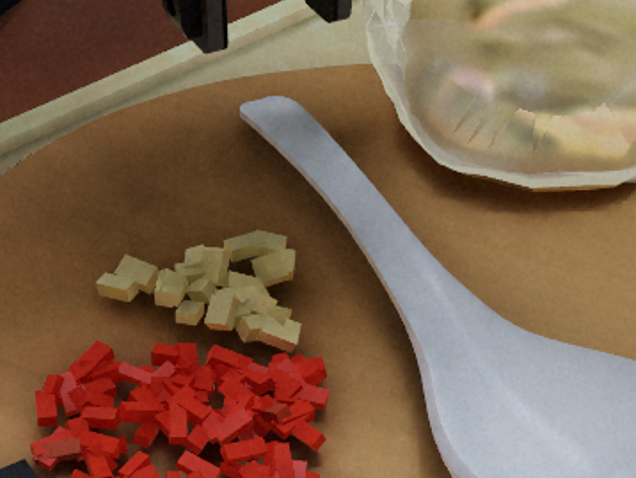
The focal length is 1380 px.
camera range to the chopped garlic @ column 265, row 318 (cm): 41.5
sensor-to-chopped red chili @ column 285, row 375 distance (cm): 40.4
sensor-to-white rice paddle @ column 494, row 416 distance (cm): 40.7
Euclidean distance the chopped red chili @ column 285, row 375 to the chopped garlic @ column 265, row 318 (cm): 2.1
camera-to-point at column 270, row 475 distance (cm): 38.0
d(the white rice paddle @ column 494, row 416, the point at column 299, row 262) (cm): 8.5
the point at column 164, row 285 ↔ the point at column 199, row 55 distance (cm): 14.8
